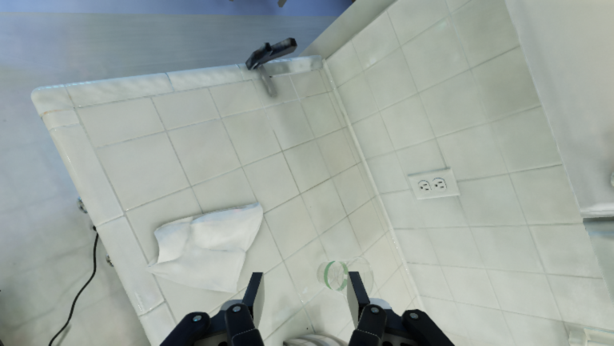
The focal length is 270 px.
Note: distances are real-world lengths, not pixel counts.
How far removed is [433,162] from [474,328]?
0.474m

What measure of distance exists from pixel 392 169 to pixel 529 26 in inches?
20.84

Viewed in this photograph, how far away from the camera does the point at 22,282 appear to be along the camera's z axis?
38.45 inches

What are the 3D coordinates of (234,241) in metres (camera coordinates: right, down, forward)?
(-0.141, 0.133, 0.524)

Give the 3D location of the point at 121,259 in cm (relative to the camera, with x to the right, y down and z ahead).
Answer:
(-29.1, 13.6, 42.4)

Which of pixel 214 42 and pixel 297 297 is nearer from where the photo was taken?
pixel 297 297

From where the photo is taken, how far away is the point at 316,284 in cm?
62.6

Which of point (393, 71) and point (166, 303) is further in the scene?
point (393, 71)

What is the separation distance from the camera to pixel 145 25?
4.572 feet

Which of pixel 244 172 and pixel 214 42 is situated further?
pixel 214 42

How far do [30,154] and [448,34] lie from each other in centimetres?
146.9

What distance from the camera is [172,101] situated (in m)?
0.516

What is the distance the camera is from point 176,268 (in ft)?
1.524

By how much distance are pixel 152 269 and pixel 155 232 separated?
0.203 ft

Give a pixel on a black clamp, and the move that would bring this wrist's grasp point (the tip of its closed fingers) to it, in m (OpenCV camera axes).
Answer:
(265, 56), offset (-0.089, -0.328, 0.392)

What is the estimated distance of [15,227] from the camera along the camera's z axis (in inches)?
39.04

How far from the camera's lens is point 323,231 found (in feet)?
2.191

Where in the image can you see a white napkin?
(218, 261)

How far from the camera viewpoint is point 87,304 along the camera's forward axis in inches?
41.96
